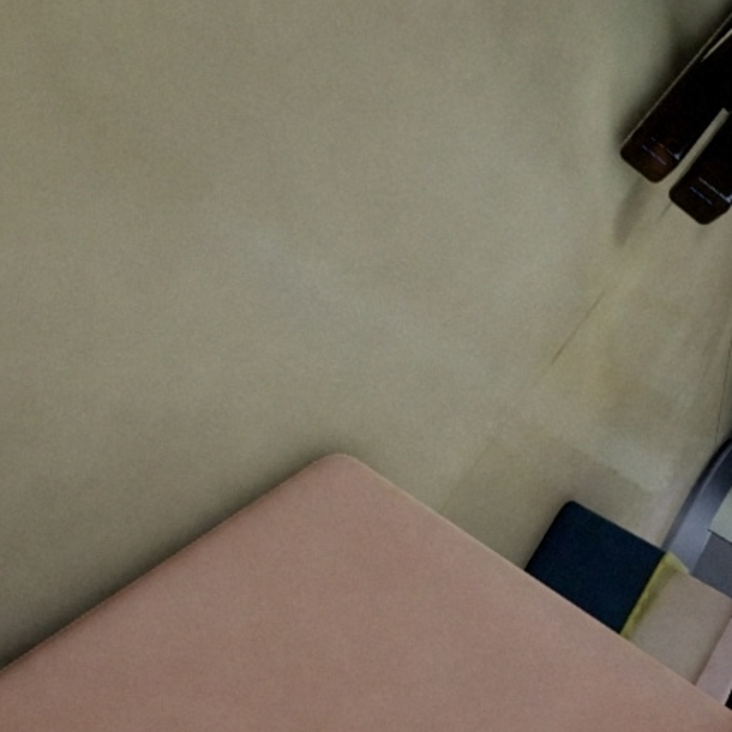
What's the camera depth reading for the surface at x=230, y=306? 17.5cm
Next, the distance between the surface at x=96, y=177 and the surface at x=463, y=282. 14.8cm
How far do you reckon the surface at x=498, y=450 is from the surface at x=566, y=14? 23.2cm
